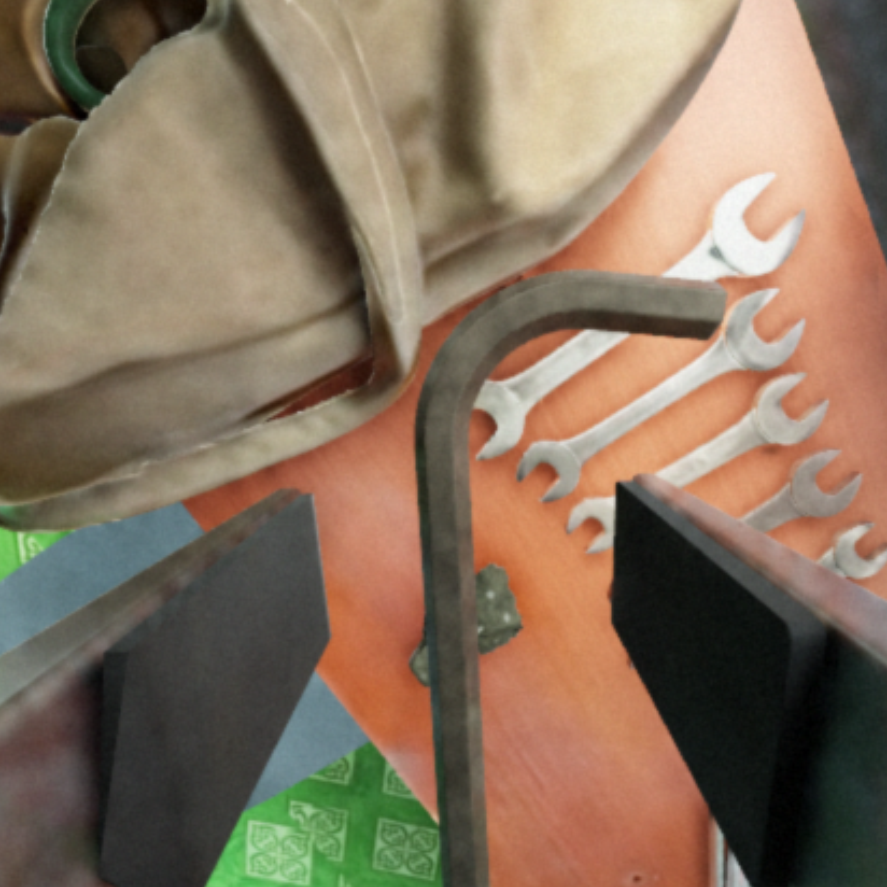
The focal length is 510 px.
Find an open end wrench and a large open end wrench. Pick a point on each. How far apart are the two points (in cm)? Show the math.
Open end wrench: pixel (756, 433), depth ~ 25.0 cm
Large open end wrench: pixel (702, 263), depth ~ 22.7 cm
Offset in the image plane ~ 8.1 cm
Depth offset = 25.0 - 22.7 = 2.3 cm
Total distance = sqrt(offset in the image plane**2 + depth offset**2) = sqrt(8.1**2 + 2.3**2) = 8.4 cm
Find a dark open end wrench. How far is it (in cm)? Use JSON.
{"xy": [773, 511], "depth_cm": 26.0}
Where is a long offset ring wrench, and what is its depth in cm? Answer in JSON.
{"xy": [715, 883], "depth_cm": 31.4}
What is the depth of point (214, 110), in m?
0.140
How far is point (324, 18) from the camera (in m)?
0.131
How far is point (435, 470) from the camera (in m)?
0.099
